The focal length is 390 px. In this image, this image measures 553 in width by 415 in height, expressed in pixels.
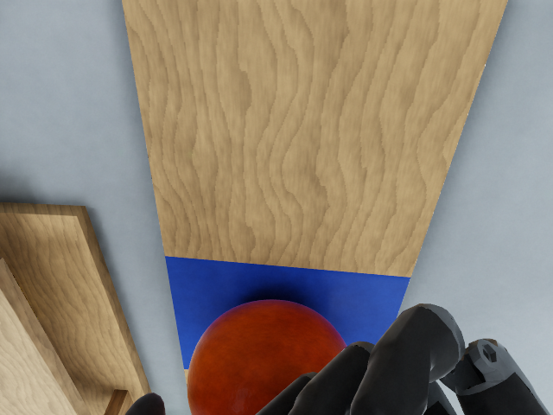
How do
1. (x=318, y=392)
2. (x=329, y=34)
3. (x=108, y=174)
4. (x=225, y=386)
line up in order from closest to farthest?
(x=318, y=392)
(x=329, y=34)
(x=225, y=386)
(x=108, y=174)

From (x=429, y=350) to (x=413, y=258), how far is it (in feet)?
0.323

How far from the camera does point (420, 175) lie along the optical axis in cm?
14.2

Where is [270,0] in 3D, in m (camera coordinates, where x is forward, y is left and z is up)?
(0.112, 0.002, 0.059)

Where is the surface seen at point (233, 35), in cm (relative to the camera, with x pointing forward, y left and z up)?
(11.8, 1.3, 5.2)

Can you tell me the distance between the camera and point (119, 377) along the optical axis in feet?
0.797

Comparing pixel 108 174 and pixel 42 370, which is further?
pixel 42 370

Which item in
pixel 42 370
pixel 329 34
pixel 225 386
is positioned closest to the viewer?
pixel 329 34

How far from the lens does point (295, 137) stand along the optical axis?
0.137 meters

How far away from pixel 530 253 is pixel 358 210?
3.33 inches

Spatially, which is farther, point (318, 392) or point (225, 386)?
point (225, 386)

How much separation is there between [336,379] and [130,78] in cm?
12.0

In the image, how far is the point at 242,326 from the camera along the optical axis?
0.504 ft

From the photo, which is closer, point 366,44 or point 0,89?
point 366,44

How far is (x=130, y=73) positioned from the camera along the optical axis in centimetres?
13.9

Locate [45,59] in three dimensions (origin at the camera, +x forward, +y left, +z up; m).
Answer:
(0.138, 0.082, 0.052)

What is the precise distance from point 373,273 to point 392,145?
0.062m

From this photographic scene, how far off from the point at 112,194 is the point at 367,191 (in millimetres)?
109

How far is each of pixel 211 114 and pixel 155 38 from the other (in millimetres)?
29

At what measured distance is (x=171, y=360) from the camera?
9.57 inches

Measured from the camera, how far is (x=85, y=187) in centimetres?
16.9

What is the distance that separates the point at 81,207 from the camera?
6.84 inches

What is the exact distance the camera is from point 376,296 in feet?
0.590
